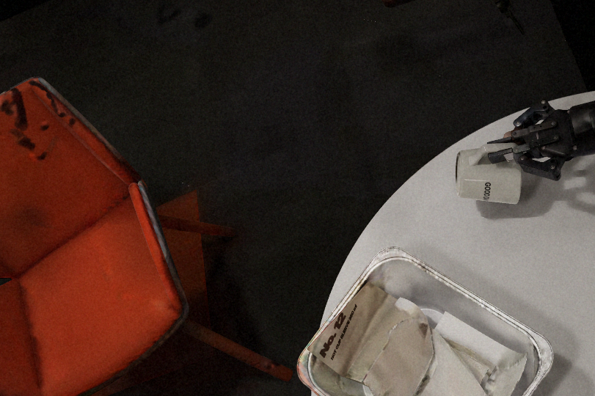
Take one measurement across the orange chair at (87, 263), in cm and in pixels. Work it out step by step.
Real size ≈ 76.0 cm
Opposite edges: (19, 83), (129, 371)
Size in pixels = sqrt((129 - 19)^2 + (371 - 83)^2) = 308 px
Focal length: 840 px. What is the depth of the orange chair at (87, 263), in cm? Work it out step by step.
Distance from the camera = focal length * real size / size in pixels = 840 * 76.0 / 308 = 207.3 cm
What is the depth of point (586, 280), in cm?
124.3
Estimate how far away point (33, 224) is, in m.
2.278
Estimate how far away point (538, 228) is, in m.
1.320
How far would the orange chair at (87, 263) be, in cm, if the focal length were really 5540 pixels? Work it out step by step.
Distance from the camera = focal length * real size / size in pixels = 5540 * 76.0 / 308 = 1367.0 cm
